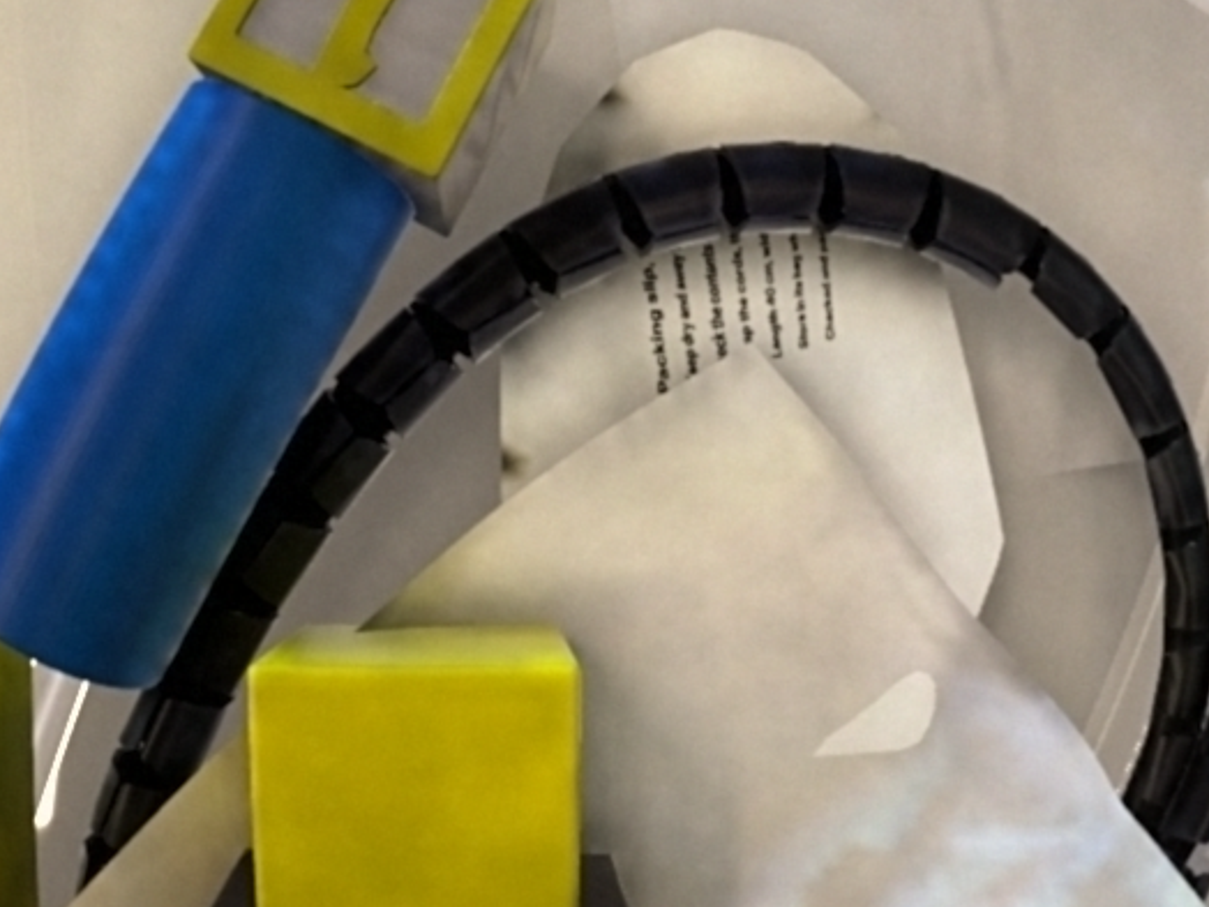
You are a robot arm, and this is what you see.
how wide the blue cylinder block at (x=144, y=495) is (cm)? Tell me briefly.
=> 2.7 centimeters
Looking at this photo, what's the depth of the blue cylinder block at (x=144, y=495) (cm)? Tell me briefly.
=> About 9.6 centimeters.
